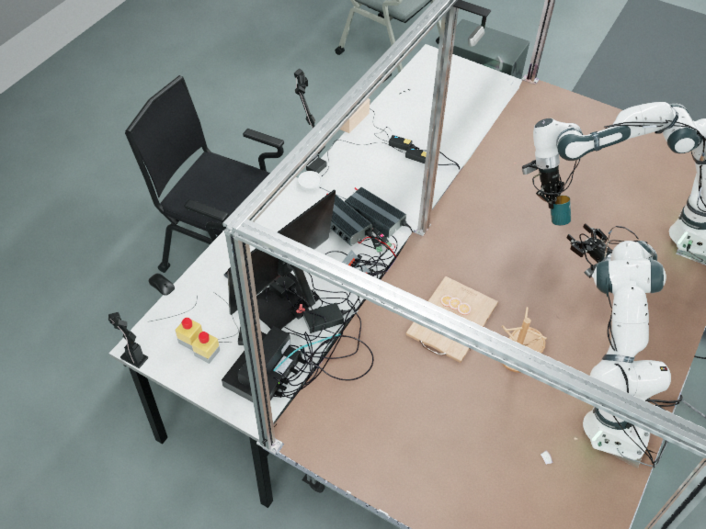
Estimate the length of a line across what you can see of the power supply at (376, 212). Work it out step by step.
Physical size ≈ 25.7 cm
Opposite edges: (351, 195), (399, 227)
Size in pixels = √((399 - 351)² + (227 - 195)²) = 58 px
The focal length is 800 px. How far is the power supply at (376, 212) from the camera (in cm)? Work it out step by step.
Depth = focal length × physical size / size in pixels = 800 × 25.7 / 58 = 354.5 cm
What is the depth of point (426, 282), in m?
3.24
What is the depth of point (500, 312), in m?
3.15
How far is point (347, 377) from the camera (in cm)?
295.1
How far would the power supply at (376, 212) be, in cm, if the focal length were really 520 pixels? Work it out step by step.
Depth = focal length × physical size / size in pixels = 520 × 25.7 / 58 = 230.4 cm
